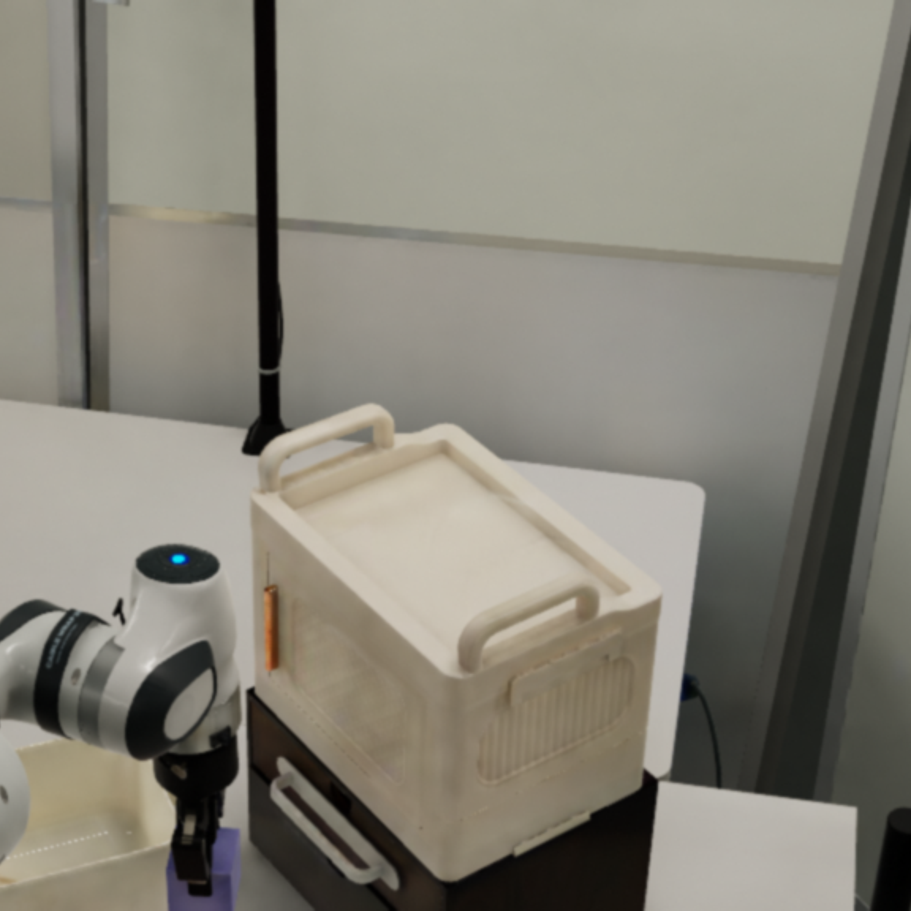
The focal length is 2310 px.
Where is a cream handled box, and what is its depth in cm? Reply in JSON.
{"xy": [430, 797], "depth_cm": 210.0}
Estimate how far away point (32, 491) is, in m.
2.992
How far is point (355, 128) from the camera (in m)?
2.905
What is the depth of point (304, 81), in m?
2.875
